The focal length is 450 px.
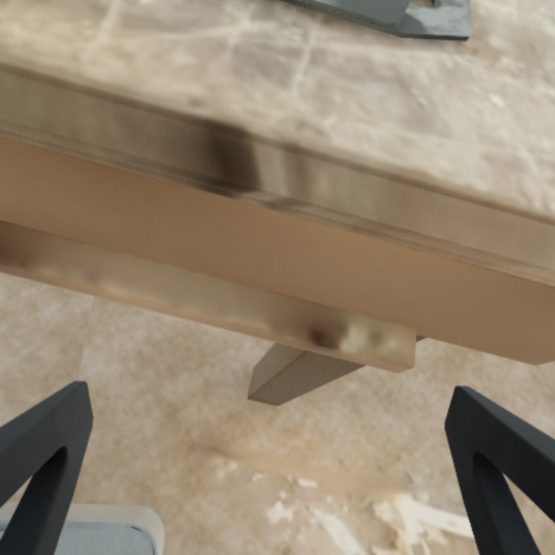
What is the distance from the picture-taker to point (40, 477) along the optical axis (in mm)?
98

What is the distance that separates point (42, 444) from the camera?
88mm

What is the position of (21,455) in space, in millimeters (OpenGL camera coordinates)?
(-46, -32, -81)

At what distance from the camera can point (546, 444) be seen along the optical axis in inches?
3.25

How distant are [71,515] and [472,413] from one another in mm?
719

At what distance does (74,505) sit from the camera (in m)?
0.759

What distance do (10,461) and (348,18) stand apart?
0.180 metres

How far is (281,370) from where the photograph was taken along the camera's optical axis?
63.2 cm

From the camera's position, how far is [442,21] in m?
0.181

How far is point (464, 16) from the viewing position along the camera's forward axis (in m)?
0.185

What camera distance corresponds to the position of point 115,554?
0.620 metres

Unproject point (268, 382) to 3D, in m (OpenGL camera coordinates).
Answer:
(-0.017, -0.165, -0.732)

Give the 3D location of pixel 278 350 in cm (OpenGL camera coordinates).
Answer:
(-0.1, -11.0, -70.9)

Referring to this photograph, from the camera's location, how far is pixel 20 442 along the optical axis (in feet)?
0.264
